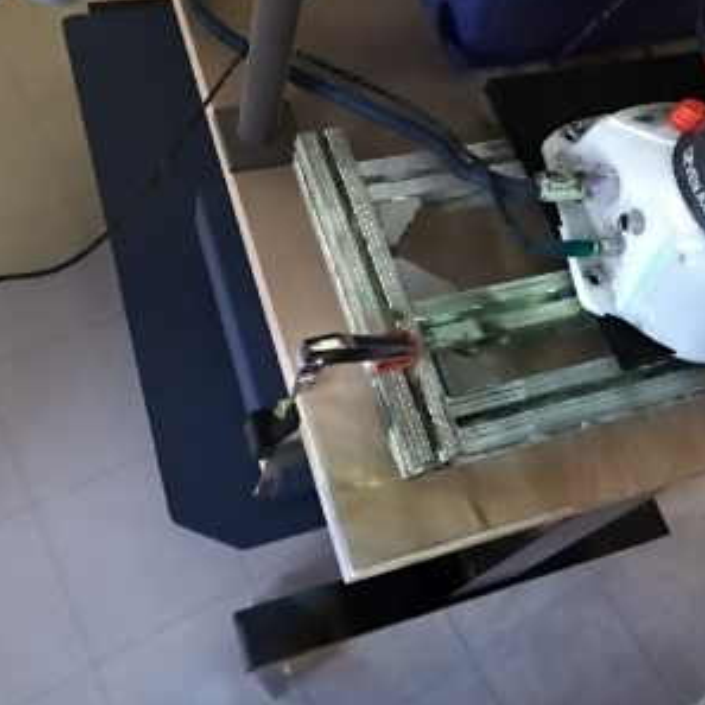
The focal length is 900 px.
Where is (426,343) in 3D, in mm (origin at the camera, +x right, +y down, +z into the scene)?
(51, -9, 634)

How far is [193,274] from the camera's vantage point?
4.326 feet

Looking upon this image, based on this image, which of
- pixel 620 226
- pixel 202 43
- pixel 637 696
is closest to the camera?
pixel 620 226

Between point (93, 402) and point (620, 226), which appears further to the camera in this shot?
point (93, 402)

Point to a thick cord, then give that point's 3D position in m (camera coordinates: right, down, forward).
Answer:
(359, 105), at (0.005, -0.196, 0.690)

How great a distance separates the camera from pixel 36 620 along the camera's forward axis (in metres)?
1.230

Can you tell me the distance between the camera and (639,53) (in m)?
0.851

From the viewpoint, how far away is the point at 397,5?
81.7cm

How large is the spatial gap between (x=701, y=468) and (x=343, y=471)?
0.267m

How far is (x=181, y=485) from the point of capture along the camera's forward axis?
1193 millimetres

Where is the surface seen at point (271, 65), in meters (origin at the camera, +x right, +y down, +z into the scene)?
(-0.058, -0.205, 0.617)

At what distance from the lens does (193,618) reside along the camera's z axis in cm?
127.1

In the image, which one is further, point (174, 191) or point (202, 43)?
point (174, 191)

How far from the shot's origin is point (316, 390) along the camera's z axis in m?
0.644

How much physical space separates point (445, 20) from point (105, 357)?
2.723 ft

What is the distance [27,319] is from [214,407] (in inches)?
14.77

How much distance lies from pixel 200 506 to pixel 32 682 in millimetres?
307

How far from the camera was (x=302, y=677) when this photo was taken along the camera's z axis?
1.269 meters
